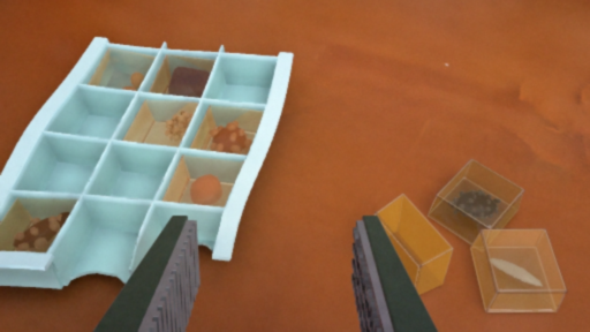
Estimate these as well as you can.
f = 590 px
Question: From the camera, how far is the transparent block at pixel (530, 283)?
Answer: 9.1 inches

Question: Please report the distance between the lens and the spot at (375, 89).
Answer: 12.9 inches

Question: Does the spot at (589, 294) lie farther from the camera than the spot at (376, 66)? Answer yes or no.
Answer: No

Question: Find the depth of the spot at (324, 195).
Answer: 11.0 inches

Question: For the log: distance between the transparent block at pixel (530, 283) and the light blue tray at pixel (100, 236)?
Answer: 7.0 inches

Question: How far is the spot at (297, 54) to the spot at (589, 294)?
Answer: 7.8 inches

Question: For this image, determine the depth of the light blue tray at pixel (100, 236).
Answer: 10.1 inches

